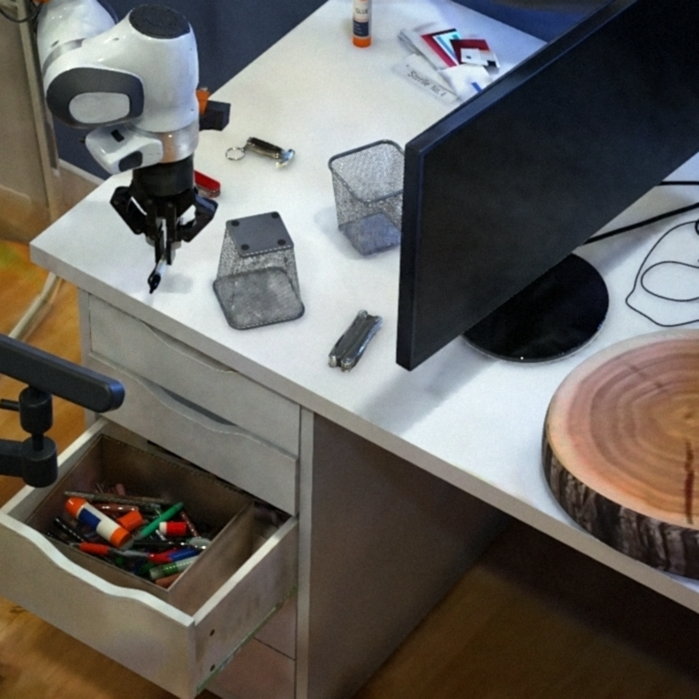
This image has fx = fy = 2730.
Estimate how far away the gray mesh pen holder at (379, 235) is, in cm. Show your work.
Real size: about 13.7 cm
Edge pixels: (363, 145), (381, 253)
Size in pixels = sqrt((381 - 363)^2 + (253 - 145)^2) = 109 px
Distance = focal length * real size / size in pixels = 2730 * 13.7 / 109 = 343.1 cm
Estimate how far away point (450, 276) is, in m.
3.08
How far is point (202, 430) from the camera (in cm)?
345.7
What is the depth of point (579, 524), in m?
3.08
